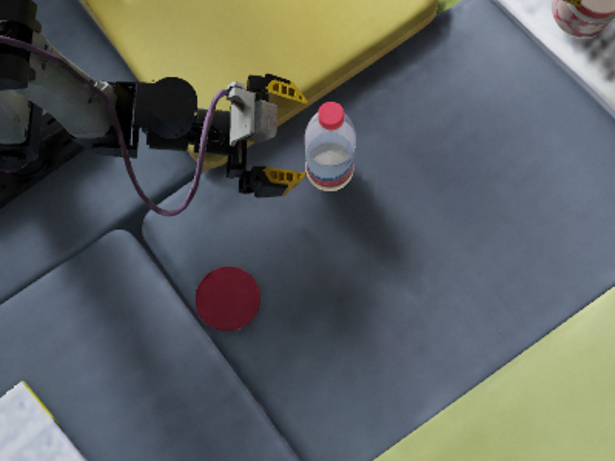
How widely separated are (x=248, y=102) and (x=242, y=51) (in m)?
0.242

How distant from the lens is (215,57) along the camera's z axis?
124.2cm

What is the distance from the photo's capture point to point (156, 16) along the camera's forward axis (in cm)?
125.9

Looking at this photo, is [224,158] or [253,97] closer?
[253,97]

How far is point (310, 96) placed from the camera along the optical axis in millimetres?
1243

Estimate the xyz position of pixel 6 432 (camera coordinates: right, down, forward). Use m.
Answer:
(-0.396, 0.266, 1.157)

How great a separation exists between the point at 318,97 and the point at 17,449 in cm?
63.3

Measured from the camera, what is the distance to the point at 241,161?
1.078 metres

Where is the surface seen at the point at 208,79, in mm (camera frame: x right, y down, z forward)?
(-140, -215, 1235)

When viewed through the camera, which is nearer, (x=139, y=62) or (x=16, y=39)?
(x=16, y=39)

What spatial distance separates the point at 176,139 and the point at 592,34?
0.619m

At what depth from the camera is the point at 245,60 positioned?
124.0cm

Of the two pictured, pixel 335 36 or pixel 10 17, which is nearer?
pixel 10 17

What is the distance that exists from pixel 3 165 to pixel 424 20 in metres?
0.626

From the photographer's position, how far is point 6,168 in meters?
1.155

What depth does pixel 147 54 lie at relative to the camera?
4.087 feet

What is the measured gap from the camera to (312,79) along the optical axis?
4.050ft
